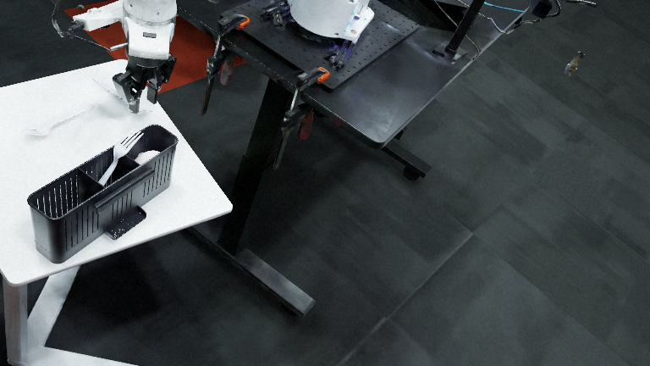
(1) Which is further off, point (213, 30) or the white fork located at (46, 131)? Reply in plain English.
Solution: In terms of distance to the camera, between point (213, 30) and the white fork located at (46, 131) the larger belongs to point (213, 30).
(2) In this image, is point (24, 142) over 2000 mm away from the camera? Answer yes or no.
Solution: no
(3) How far is point (85, 100) to the white fork located at (46, 131), in millimeters? Reply in plain English.
Solution: Measured point to point, point (85, 100) and the white fork located at (46, 131) are 117 mm apart.
